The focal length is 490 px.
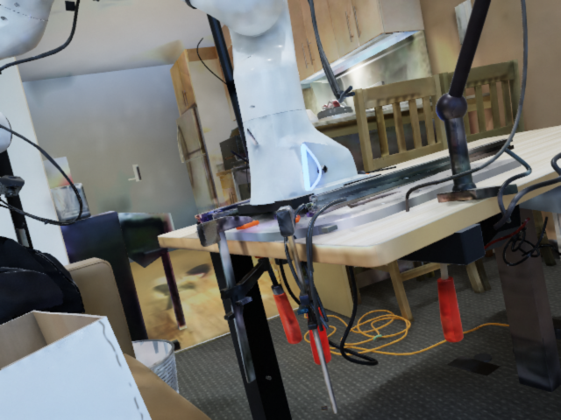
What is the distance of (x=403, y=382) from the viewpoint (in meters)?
1.695

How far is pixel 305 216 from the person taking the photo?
749 millimetres

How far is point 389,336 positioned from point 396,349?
0.123 metres

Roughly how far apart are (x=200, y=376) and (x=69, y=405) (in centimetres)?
192.1

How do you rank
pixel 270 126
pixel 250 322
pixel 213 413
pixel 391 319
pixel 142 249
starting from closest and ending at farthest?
pixel 270 126
pixel 250 322
pixel 213 413
pixel 391 319
pixel 142 249

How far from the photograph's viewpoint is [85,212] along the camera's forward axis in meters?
2.539

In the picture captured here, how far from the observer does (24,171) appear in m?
2.224

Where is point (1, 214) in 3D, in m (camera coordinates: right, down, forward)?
(-1.261, 0.022, 2.217)

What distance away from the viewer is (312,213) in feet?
2.367

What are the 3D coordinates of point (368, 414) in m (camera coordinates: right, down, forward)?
(0.278, 0.646, 1.550)

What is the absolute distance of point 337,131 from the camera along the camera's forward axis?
2369 mm

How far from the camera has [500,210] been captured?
624 millimetres

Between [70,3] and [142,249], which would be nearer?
[70,3]

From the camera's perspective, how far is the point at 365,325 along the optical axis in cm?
230.3

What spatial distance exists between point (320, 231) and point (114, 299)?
827 millimetres

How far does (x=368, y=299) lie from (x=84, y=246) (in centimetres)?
151.8

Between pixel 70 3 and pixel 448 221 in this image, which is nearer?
pixel 448 221

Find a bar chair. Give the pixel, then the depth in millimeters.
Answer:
[382,91], 2167 millimeters
